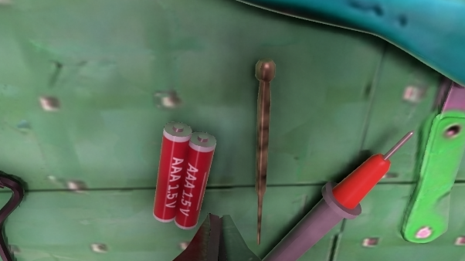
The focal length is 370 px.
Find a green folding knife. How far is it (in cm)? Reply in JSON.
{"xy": [422, 218], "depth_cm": 15.5}
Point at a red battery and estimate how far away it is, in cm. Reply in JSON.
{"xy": [193, 195], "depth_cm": 14.2}
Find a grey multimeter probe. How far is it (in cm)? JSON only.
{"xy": [367, 174], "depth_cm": 13.1}
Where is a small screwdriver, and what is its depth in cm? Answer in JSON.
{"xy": [262, 70], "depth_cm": 11.5}
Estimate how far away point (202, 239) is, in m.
0.113
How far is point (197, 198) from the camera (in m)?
0.143
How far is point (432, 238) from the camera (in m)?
0.163
